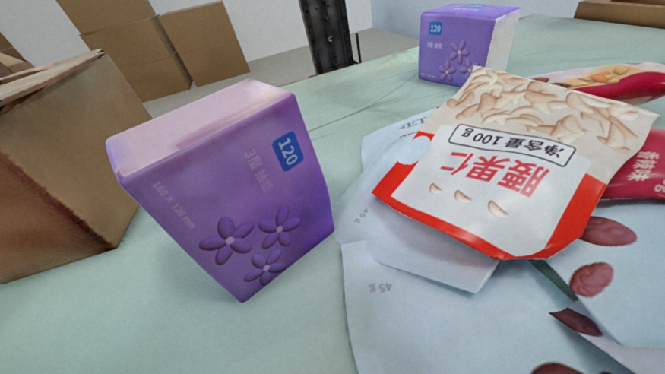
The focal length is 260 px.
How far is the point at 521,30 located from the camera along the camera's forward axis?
0.56 meters

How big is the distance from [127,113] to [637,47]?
30.44 inches

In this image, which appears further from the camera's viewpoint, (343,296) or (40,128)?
(40,128)

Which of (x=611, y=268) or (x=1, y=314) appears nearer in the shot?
(x=611, y=268)

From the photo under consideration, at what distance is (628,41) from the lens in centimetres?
40.9

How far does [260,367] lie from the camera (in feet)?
0.55

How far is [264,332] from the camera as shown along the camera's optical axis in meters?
0.18

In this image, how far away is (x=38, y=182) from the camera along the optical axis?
228mm

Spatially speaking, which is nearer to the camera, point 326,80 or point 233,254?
point 233,254

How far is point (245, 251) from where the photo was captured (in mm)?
183

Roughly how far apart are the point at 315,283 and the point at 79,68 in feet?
1.14

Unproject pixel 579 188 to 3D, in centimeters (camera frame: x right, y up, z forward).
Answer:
(15.7, -0.1, 15.2)

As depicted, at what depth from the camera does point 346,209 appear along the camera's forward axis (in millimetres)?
248

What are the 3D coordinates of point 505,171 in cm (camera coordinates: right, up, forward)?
(12.1, 1.1, 17.0)

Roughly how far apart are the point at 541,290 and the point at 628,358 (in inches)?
2.04

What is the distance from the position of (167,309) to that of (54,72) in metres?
0.27

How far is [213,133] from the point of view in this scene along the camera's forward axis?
139 mm
